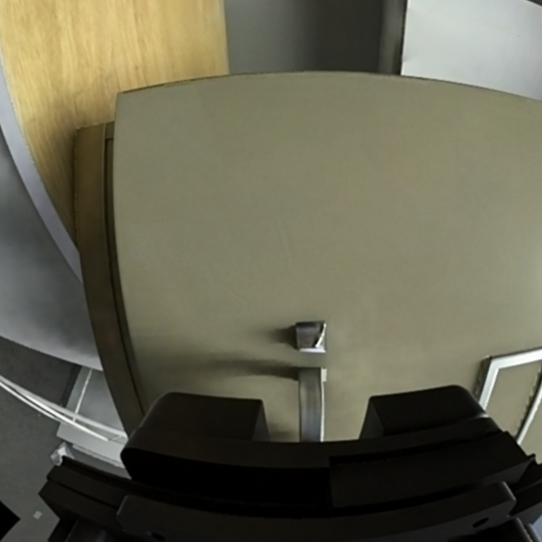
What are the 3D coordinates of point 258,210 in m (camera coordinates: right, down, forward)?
(-0.005, -0.024, 0.118)

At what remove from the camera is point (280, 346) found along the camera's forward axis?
0.13 metres

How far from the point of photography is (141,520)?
0.03 metres

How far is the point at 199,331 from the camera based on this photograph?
0.449ft

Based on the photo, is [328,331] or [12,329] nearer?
[328,331]

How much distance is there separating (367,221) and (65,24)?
0.997 ft

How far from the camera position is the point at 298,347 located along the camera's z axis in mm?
129

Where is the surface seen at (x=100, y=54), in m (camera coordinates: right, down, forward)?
(-0.188, -0.213, 0.223)

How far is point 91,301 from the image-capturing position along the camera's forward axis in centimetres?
26.2

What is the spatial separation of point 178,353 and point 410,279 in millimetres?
113

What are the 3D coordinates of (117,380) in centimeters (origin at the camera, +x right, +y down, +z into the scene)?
(-16.5, 12.0, 28.4)

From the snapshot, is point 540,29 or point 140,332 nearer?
point 140,332

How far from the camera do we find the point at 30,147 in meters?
0.17

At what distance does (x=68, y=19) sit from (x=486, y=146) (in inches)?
13.24

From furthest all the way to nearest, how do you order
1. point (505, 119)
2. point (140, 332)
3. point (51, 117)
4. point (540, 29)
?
point (540, 29)
point (51, 117)
point (140, 332)
point (505, 119)

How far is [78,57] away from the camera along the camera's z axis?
19.5cm

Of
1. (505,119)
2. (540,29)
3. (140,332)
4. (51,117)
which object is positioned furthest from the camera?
(540,29)

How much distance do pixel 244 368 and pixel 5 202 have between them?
0.33m

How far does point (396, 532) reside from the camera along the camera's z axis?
2.3cm

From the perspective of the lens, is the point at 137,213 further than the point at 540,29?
No

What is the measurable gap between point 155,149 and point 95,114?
21.0 centimetres

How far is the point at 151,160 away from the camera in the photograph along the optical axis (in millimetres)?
119

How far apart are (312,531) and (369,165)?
0.11 metres
